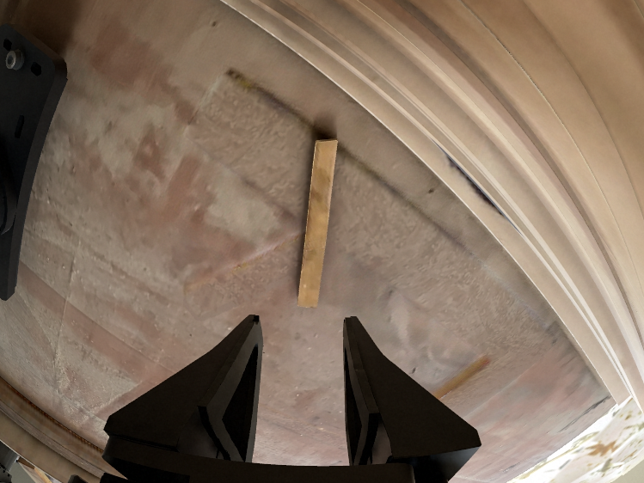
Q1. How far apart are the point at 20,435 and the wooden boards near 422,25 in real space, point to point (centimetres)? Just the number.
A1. 62.2

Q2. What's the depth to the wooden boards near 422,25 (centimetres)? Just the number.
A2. 6.1

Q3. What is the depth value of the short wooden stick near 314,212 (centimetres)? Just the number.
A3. 17.0

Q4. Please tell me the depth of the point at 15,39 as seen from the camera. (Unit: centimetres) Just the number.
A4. 9.8

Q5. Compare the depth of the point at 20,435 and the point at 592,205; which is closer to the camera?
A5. point at 592,205

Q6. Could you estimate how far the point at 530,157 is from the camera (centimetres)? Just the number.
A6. 8.3

